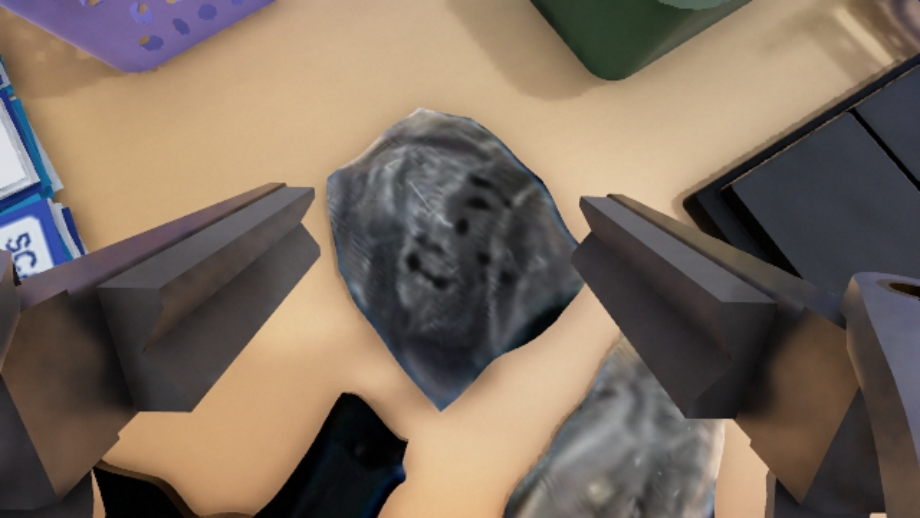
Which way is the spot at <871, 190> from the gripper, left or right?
right
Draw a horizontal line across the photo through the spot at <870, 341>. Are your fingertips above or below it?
above
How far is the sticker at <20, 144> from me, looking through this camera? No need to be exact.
about 16 centimeters
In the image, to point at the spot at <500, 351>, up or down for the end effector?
down
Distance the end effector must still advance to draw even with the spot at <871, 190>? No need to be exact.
about 4 centimeters
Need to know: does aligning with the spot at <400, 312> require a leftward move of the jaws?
yes
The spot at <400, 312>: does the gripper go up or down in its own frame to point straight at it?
down
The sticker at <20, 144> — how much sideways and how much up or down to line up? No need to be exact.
left by 17 centimeters; up by 2 centimeters
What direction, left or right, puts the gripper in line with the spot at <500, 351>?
right
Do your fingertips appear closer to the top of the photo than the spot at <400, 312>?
yes
